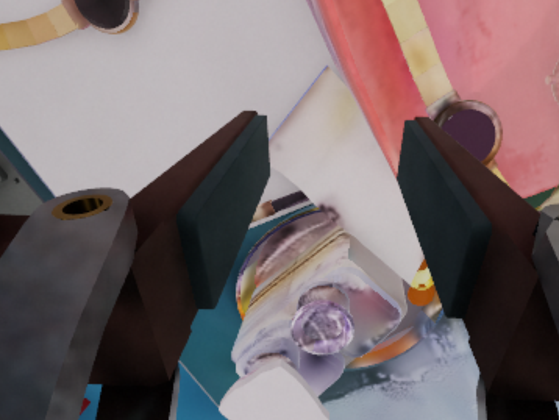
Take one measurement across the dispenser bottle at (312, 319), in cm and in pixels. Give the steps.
True size ≈ 12.3 cm
Edges: (244, 379), (380, 260)
Size in pixels = sqrt((380 - 244)^2 + (379 - 260)^2) = 181 px
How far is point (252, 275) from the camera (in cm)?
29.8
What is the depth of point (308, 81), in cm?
24.1
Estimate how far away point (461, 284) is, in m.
0.056
